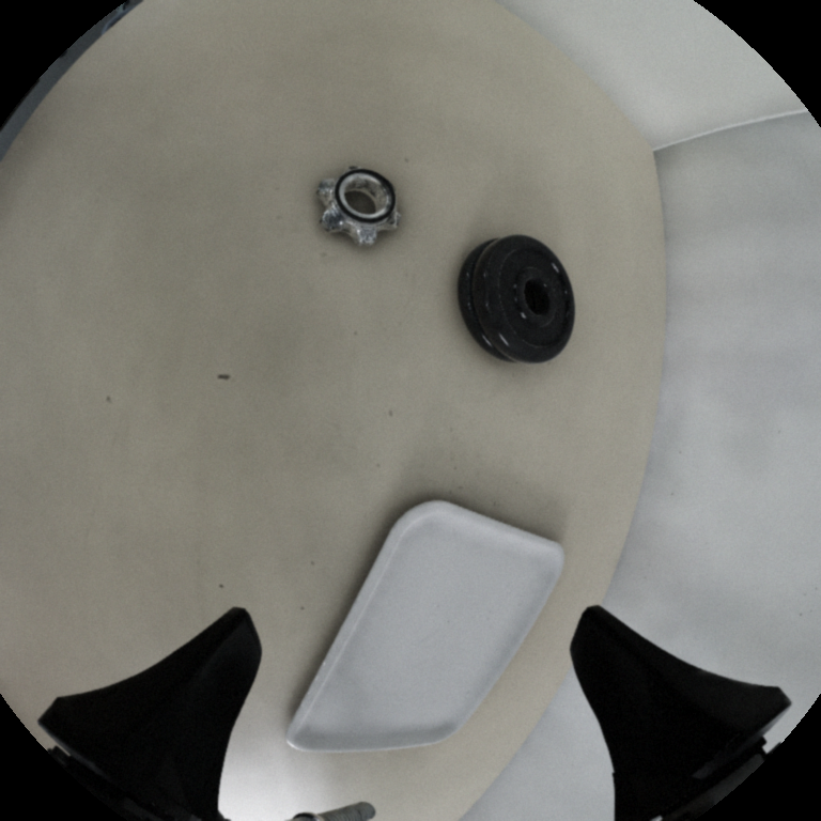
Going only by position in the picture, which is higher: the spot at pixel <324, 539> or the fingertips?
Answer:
The spot at pixel <324, 539>
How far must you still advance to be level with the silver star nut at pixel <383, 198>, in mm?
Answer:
About 124 mm
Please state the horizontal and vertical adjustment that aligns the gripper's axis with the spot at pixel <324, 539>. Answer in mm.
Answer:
54 mm left; 23 mm down
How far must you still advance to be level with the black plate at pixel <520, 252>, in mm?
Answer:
About 150 mm
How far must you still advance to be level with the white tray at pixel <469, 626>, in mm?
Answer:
About 142 mm
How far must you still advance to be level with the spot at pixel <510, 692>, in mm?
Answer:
About 169 mm
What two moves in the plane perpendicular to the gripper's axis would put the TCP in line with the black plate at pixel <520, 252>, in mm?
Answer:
73 mm right; 158 mm up
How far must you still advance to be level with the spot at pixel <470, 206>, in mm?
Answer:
About 170 mm
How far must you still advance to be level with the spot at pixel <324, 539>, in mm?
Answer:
About 105 mm
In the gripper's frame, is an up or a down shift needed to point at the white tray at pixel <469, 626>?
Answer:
Down
